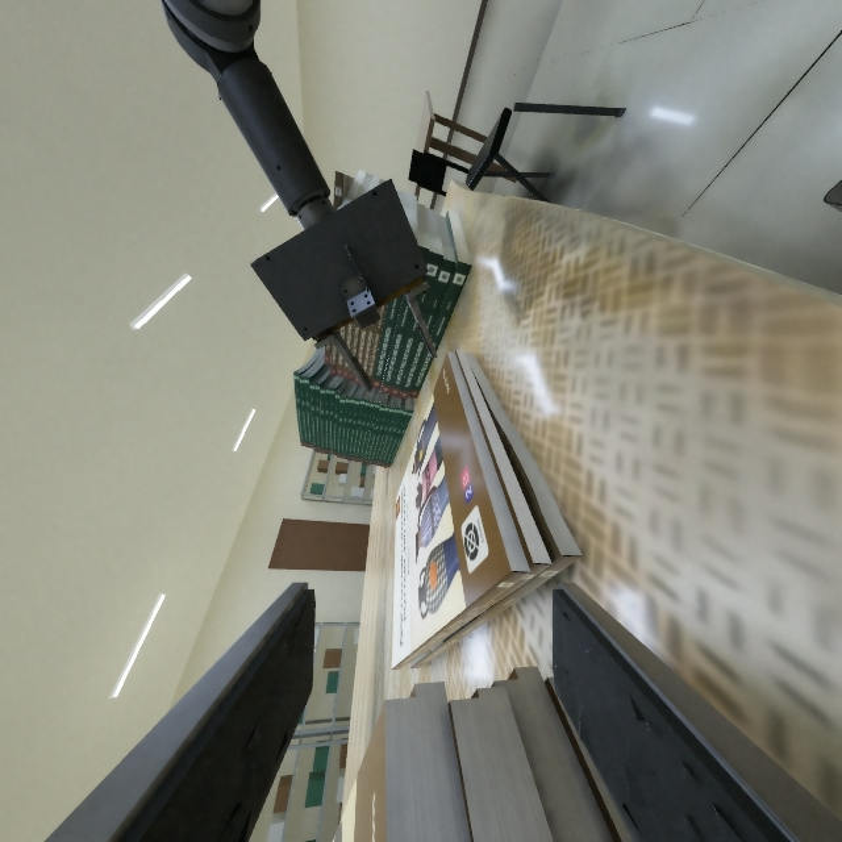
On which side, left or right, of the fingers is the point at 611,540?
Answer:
Right.
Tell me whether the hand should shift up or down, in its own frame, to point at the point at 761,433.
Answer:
Up.
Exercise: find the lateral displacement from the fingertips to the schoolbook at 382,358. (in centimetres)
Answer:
Left 7.3 cm.
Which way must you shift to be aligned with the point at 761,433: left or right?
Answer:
Right.
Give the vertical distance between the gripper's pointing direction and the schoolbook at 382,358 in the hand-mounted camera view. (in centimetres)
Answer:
Up 18.1 cm.
